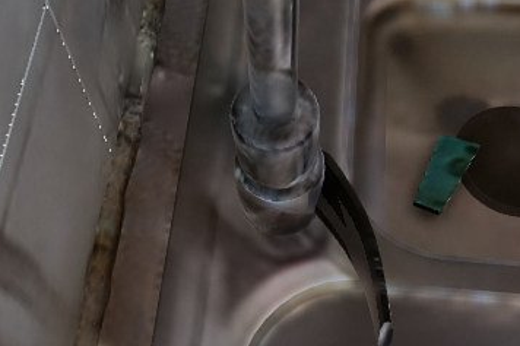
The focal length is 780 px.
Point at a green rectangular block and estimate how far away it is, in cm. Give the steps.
Location: (459, 155)
Edge pixels: (426, 167), (460, 181)
Apparent size = √((460 - 426)² + (181 - 167)²) = 37 px
Physical size ≈ 2.8 cm
Distance = focal length × physical size / apparent size = 780 × 2.8 / 37 = 59.0 cm
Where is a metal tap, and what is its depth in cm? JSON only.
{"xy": [270, 108], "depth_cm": 32.6}
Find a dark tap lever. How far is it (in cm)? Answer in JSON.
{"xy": [345, 209], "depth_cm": 39.1}
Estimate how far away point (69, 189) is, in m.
0.382
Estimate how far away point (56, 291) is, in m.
0.373
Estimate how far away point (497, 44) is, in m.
0.695
